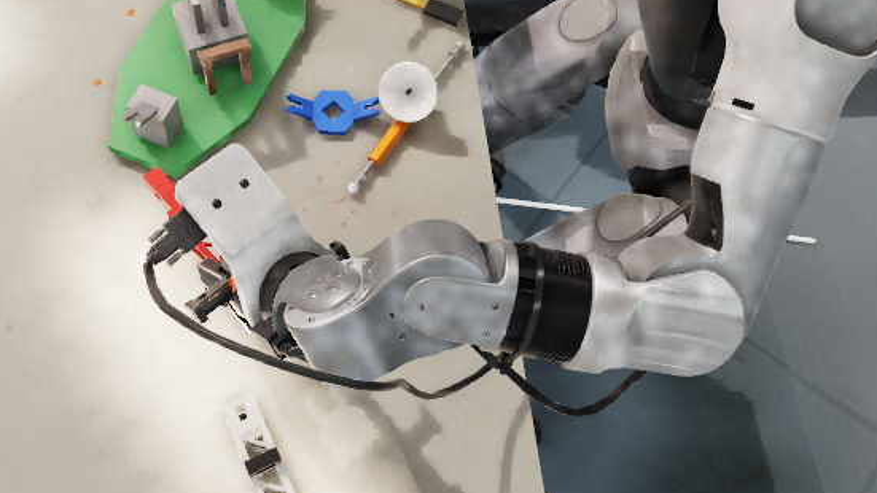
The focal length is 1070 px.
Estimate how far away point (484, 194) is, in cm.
82.1
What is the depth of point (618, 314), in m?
0.562
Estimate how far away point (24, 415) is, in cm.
71.0
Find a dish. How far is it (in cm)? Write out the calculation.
Location: (413, 80)
Endpoints: (378, 92), (438, 92)
Span in pixels = 438 - 378 = 60 px
Real span ≈ 4.7 cm
Depth = focal length · real span / span in pixels = 1070 · 4.7 / 60 = 83.8 cm
